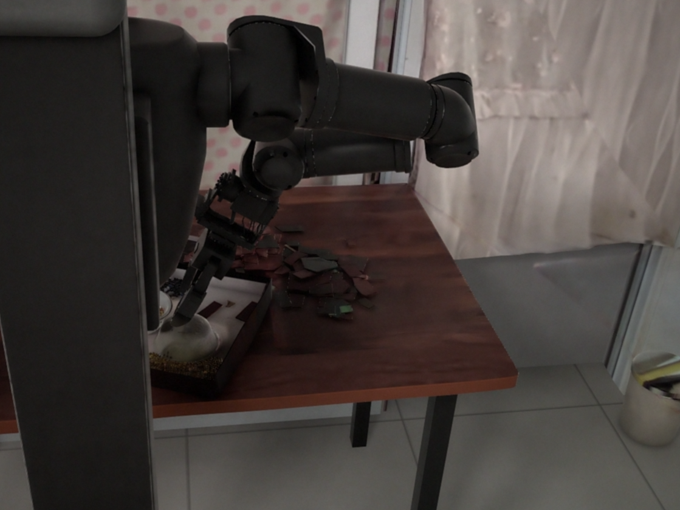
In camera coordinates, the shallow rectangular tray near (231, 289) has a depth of 162 centimeters.
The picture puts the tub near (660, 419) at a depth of 234 centimeters.
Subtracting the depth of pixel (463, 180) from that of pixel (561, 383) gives 56 centimeters.
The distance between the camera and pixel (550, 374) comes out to 264 centimeters.
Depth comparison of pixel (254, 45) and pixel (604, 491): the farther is pixel (604, 491).
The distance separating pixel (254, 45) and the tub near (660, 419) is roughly 178 centimeters.
